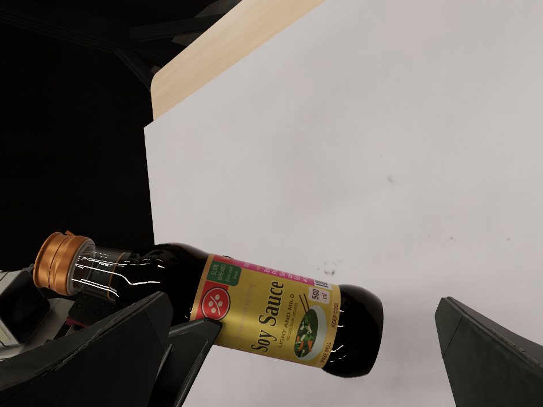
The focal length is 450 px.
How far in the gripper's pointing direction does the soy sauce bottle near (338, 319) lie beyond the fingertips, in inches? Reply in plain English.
The soy sauce bottle near (338, 319) lies ahead of the gripper tips, along the gripper axis, by 3.2 inches.
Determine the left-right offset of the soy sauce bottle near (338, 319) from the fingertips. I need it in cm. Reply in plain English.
Measured sideways from the fingers, the position of the soy sauce bottle near (338, 319) is 2.4 centimeters to the right.
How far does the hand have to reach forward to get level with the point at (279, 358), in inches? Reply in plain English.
Moving straight along its axis, the tool tip reaches the level of the point at (279, 358) after 2.6 inches.
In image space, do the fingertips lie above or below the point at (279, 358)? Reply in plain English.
In the frame, the fingertips are above the point at (279, 358).
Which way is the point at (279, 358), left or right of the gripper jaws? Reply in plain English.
Compared with the jaws, the point at (279, 358) is off to the left.
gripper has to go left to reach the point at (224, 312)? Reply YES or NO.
YES.
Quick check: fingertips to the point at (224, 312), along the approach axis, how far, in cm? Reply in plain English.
Looking down the gripper's axis, the fingertips are behind the point at (224, 312) by 7.6 centimeters.
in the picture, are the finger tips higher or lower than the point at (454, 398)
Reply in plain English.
In the picture, the finger tips appear higher than the point at (454, 398).
